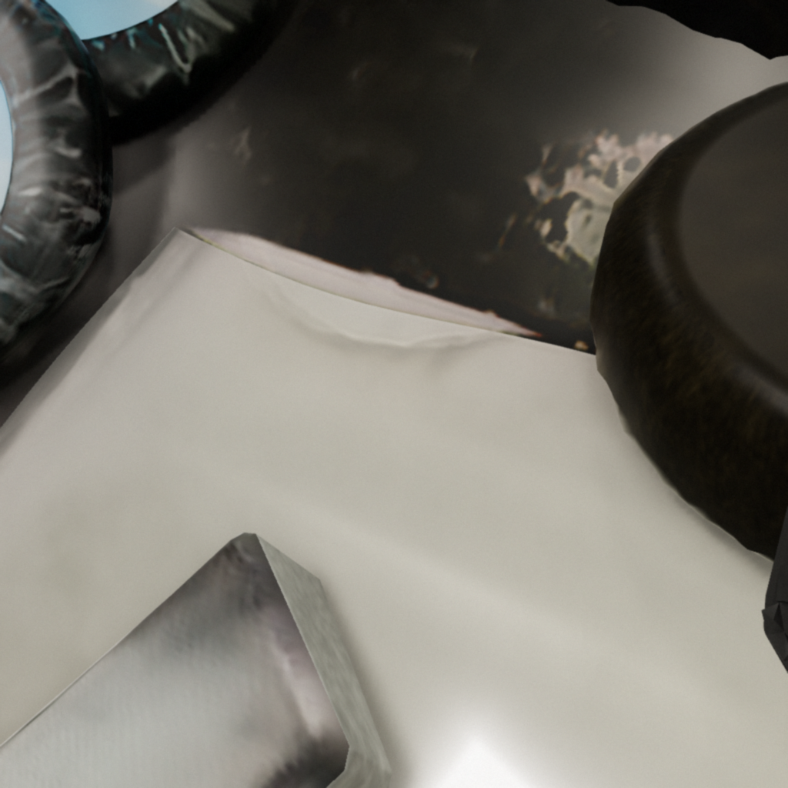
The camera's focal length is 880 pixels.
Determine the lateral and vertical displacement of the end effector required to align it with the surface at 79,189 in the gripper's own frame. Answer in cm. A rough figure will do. left: 13 and down: 2
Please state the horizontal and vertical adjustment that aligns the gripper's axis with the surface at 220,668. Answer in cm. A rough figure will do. left: 4 and down: 12
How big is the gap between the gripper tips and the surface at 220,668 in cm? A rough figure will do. 17
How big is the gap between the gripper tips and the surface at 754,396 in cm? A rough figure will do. 17
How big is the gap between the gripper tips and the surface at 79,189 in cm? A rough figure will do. 32
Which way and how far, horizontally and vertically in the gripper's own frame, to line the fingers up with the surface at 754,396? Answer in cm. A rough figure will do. right: 10 and down: 4
